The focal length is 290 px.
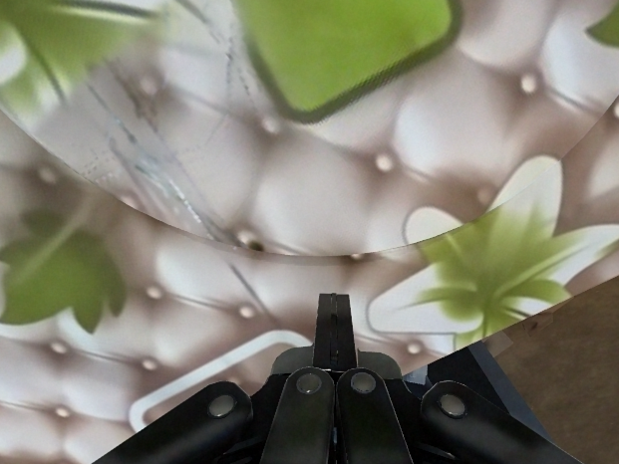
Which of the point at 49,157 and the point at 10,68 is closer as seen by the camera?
the point at 10,68

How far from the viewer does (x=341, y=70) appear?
0.308 ft

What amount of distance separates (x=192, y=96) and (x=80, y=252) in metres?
0.083

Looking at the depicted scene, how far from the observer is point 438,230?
0.348 feet

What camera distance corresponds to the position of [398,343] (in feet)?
0.443

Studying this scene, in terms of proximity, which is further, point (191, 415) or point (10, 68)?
point (10, 68)

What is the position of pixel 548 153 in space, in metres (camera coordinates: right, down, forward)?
(0.088, -0.029, 0.100)

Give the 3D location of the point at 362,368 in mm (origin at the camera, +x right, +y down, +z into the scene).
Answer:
(13, 34, 71)

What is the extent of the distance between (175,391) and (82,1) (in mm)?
158

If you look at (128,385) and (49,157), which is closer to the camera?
(49,157)

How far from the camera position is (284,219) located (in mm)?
105

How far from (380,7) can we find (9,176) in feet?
0.479

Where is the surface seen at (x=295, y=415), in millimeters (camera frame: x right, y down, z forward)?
(-2, 38, 60)

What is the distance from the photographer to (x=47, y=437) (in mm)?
164

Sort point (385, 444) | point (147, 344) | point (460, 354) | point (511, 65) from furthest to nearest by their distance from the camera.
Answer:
point (460, 354), point (147, 344), point (511, 65), point (385, 444)

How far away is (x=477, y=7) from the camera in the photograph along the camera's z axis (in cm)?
8.9

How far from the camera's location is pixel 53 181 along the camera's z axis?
0.118 m

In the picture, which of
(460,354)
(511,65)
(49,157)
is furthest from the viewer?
(460,354)

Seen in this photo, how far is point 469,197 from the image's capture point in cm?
10.3

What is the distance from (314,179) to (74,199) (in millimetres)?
94

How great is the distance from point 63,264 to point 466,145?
0.547ft

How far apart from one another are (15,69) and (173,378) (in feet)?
0.438

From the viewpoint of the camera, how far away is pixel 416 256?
121mm
